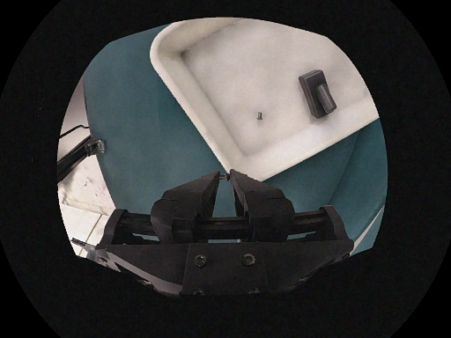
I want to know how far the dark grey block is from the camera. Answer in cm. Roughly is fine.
16 centimetres

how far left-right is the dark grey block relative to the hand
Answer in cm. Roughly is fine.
12 centimetres to the right

